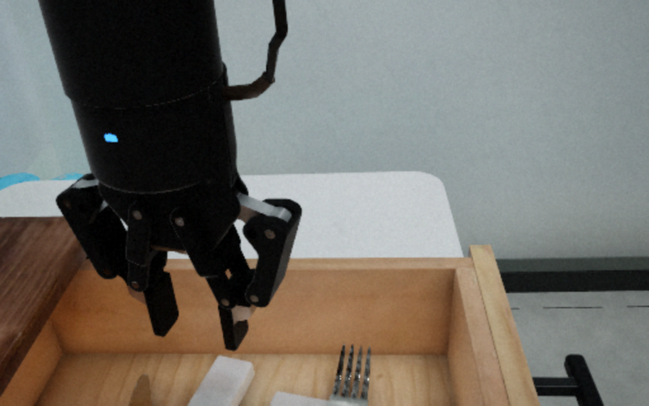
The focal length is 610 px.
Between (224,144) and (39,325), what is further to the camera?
(39,325)

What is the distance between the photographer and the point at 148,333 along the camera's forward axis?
18.83 inches

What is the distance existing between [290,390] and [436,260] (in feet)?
0.474

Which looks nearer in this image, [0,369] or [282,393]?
[0,369]

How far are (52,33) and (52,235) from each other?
239 millimetres

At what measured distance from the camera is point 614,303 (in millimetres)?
1318

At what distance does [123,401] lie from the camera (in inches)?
17.72

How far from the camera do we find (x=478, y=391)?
1.130 feet

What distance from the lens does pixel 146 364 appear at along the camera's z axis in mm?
480

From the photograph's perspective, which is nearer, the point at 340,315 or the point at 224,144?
the point at 224,144

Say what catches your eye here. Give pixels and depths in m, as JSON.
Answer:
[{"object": "silver fork", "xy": [334, 397], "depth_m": 0.422}]

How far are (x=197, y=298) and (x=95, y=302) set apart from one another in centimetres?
7.9

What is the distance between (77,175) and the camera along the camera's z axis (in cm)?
95.4

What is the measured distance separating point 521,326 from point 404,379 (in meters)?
0.897

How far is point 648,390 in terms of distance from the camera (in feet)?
3.670

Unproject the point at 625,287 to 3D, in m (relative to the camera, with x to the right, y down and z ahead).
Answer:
(0.665, 0.186, 1.344)

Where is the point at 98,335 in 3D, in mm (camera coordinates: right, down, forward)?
(-179, 105, 483)

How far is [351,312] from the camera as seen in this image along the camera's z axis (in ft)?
1.498
